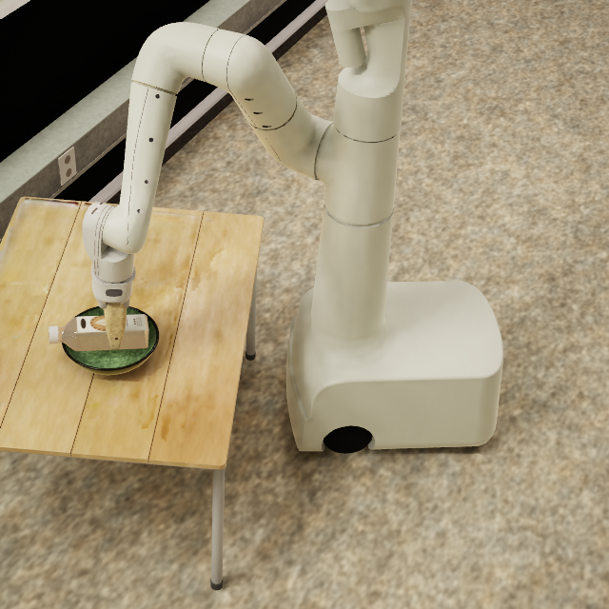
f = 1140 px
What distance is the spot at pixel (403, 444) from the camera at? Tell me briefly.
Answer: 2.81 m or so.
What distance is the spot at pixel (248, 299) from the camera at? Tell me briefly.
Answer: 2.58 m or so.
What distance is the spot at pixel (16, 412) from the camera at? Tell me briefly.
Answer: 2.29 m or so.
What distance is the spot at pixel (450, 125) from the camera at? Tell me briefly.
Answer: 4.01 m or so.
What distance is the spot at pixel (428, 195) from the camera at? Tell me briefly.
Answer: 3.69 m or so.
